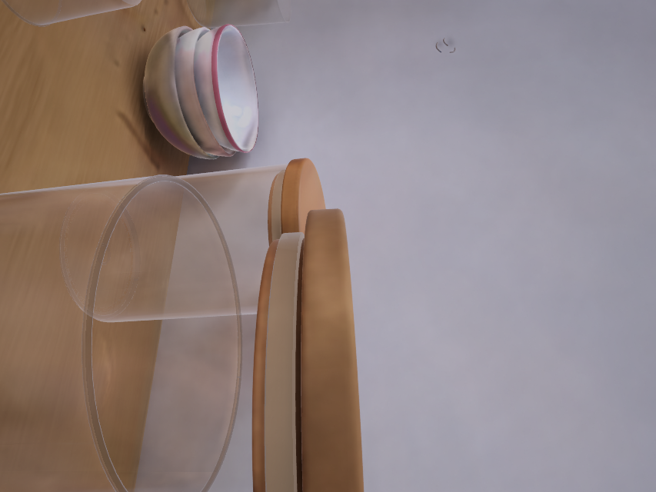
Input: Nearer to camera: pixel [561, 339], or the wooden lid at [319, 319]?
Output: wooden lid at [319, 319]
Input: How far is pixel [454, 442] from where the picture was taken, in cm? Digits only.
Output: 35
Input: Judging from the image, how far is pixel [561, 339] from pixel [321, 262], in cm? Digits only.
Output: 33
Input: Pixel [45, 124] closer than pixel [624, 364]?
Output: Yes.
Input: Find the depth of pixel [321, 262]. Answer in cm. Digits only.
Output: 10
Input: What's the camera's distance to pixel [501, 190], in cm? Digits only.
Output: 44
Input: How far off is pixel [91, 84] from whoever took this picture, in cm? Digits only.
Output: 36
